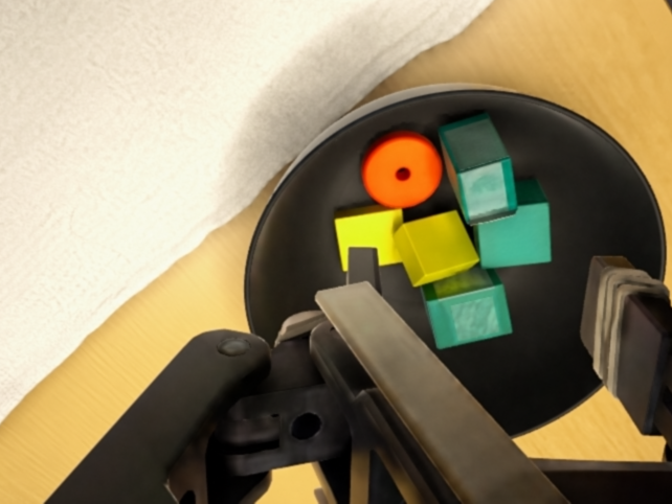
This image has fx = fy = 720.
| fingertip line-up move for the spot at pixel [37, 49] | Left: 16 cm; up: 4 cm. |
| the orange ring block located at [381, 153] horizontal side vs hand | Left. |
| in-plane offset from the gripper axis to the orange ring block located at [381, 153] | Left: 2 cm; down: 1 cm. |
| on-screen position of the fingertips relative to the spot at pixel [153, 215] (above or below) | Below. |
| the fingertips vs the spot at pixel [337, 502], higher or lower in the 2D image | Higher. |
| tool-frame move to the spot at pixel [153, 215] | Left: 12 cm; down: 4 cm; forward: 17 cm. |
